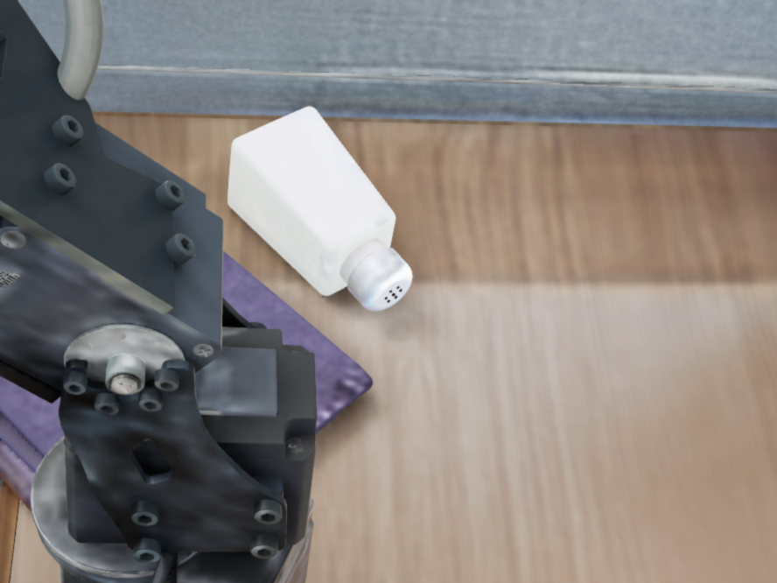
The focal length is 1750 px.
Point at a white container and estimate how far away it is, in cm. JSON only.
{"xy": [319, 196], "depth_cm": 60.3}
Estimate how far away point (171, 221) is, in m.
0.305
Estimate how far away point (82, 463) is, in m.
0.319
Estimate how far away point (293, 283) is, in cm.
61.9
